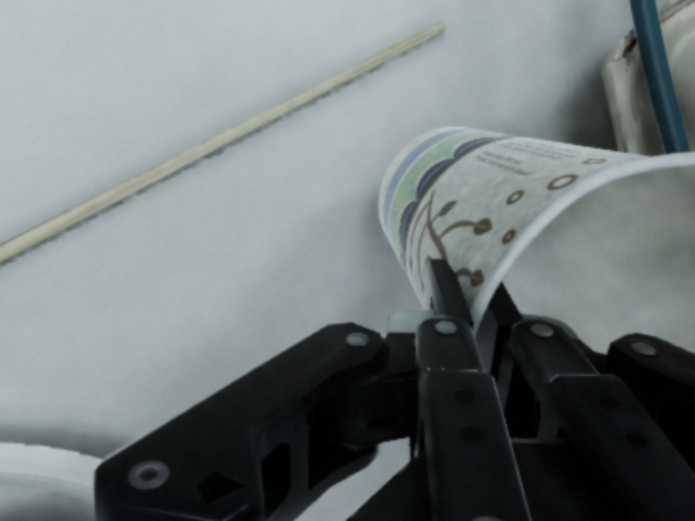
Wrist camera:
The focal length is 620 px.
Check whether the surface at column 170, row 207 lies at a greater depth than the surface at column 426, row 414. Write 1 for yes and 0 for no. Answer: 1
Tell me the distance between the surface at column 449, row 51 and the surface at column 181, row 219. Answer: approximately 13 centimeters
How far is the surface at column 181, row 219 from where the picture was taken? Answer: approximately 26 centimeters
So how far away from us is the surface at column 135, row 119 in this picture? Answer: approximately 24 centimeters
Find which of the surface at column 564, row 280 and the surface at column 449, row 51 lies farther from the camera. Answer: the surface at column 449, row 51
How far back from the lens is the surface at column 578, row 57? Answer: approximately 28 centimeters
